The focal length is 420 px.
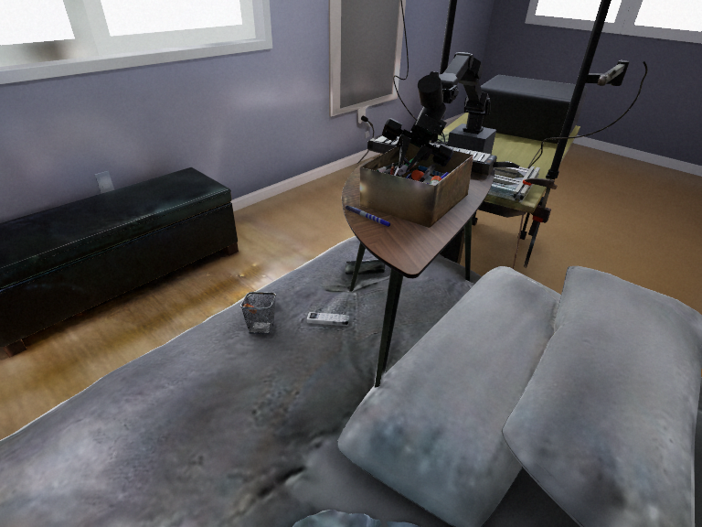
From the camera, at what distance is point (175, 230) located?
2.203 m

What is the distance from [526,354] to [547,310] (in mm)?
199

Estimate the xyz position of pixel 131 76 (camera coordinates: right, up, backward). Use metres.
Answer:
(-1.128, 0.959, -2.166)

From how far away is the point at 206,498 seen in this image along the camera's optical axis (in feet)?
3.107

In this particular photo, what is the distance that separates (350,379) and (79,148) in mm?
1882

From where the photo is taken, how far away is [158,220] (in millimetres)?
2103

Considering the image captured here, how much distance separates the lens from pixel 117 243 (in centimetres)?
200.3

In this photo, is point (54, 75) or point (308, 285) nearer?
point (308, 285)

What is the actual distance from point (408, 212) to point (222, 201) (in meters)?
1.594

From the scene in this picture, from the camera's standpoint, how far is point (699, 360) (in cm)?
100.4

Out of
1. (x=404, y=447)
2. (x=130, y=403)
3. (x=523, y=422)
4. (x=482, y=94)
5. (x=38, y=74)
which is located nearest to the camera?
(x=523, y=422)

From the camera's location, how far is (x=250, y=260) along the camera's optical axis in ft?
8.277

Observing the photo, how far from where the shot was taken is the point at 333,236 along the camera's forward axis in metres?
2.766

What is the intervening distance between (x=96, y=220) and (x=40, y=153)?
0.419 metres

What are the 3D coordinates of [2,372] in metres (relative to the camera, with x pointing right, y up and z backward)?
(-1.491, -0.467, -1.804)

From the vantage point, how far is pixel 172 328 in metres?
2.044

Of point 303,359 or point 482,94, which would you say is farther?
point 482,94
